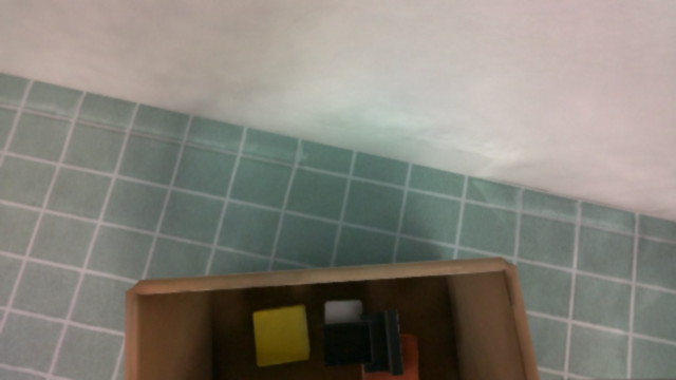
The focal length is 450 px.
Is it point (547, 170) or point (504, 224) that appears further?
point (504, 224)

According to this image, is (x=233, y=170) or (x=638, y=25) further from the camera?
(x=233, y=170)

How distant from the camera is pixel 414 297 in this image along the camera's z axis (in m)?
0.342

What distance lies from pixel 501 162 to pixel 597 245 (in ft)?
0.377

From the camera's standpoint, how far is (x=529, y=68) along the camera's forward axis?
8.11 inches

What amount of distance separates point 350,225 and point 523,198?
14.2cm

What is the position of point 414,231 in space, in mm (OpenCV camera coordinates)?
(61, 33, 360)

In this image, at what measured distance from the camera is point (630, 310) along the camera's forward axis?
1.145 feet

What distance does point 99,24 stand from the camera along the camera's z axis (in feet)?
0.851

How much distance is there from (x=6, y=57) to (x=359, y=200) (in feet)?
0.959

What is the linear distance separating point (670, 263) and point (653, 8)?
281 mm

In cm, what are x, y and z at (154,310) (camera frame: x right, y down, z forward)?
(-9.6, 6.3, 23.6)

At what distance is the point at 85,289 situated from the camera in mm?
347

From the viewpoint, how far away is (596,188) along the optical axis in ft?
1.095

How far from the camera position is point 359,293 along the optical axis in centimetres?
34.2

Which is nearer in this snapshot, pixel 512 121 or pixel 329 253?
pixel 512 121

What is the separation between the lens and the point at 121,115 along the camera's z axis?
379mm
